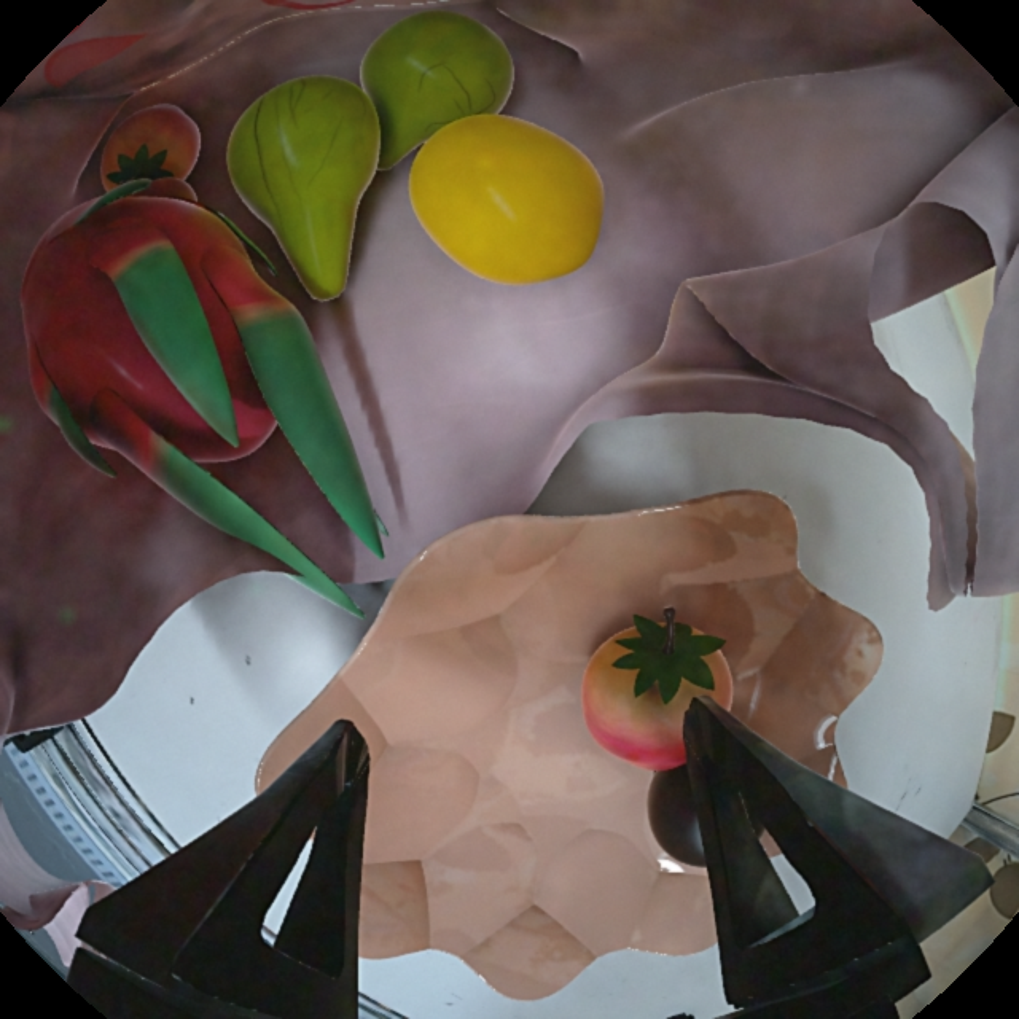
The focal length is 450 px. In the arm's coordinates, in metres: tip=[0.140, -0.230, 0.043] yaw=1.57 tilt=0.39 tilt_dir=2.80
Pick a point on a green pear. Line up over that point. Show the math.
Green pear: at (282, 171)
Spot straight below the gripper: (495, 646)
Offset right in the picture ≈ -0.068 m
Offset up in the picture ≈ 0.174 m
Picture right, in the arm's axes = (cos(yaw), sin(yaw)) = (cos(1.57), sin(1.57)) = (0.001, 1.000)
Picture up, in the arm's axes = (-sin(yaw), cos(yaw)) = (-1.000, 0.001)
Move = offset right × picture right + offset up × picture up = -0.068 × (0.001, 1.000) + 0.174 × (-1.000, 0.001) = (-0.174, -0.068) m
Target = tip + move = (0.140, -0.230) + (-0.174, -0.068) = (-0.034, -0.298) m
Length of the move = √((-0.174)² + (-0.068)²) = 0.187 m
Lined up to begin with (within 0.02 m)? 0.187 ≥ 0.02, so no
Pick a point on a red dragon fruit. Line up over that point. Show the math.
Red dragon fruit: at (109, 341)
Spot straight below the gripper: (495, 646)
Offset right in the picture ≈ -0.109 m
Offset up in the picture ≈ 0.107 m
Picture right, in the arm's axes = (cos(yaw), sin(yaw)) = (cos(1.57), sin(1.57)) = (0.001, 1.000)
Picture up, in the arm's axes = (-sin(yaw), cos(yaw)) = (-1.000, 0.001)
Move = offset right × picture right + offset up × picture up = -0.109 × (0.001, 1.000) + 0.107 × (-1.000, 0.001) = (-0.107, -0.109) m
Target = tip + move = (0.140, -0.230) + (-0.107, -0.109) = (0.033, -0.339) m
Length of the move = √((-0.107)² + (-0.109)²) = 0.153 m
Lined up to begin with (within 0.02 m)? 0.153 ≥ 0.02, so no
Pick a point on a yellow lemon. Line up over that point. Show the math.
Yellow lemon: at (480, 175)
Spot straight below the gripper: (495, 646)
Offset right in the picture ≈ 0.000 m
Offset up in the picture ≈ 0.156 m
Picture right, in the arm's axes = (cos(yaw), sin(yaw)) = (cos(1.57), sin(1.57)) = (0.001, 1.000)
Picture up, in the arm's axes = (-sin(yaw), cos(yaw)) = (-1.000, 0.001)
Move = offset right × picture right + offset up × picture up = 0.000 × (0.001, 1.000) + 0.156 × (-1.000, 0.001) = (-0.156, 0.000) m
Target = tip + move = (0.140, -0.230) + (-0.156, 0.000) = (-0.016, -0.230) m
Length of the move = √((-0.156)² + 0.000²) = 0.156 m
Lined up to begin with (within 0.02 m)? 0.156 ≥ 0.02, so no
